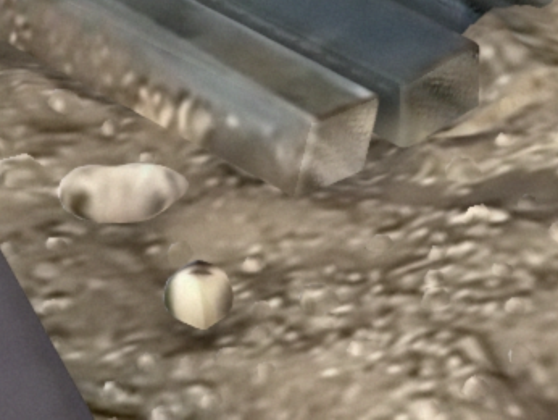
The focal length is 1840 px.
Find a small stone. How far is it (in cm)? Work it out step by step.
Location: (139, 188)
Edge pixels: (59, 197), (188, 188)
Size in pixels = sqrt((188 - 59)**2 + (197 - 188)**2) = 129 px
Physical size ~ 2.9 cm
Depth = focal length * physical size / size in pixels = 1840 * 2.9 / 129 = 41.4 cm
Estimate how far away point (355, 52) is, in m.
0.44
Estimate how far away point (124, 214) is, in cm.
41.0
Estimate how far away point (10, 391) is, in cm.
34.7
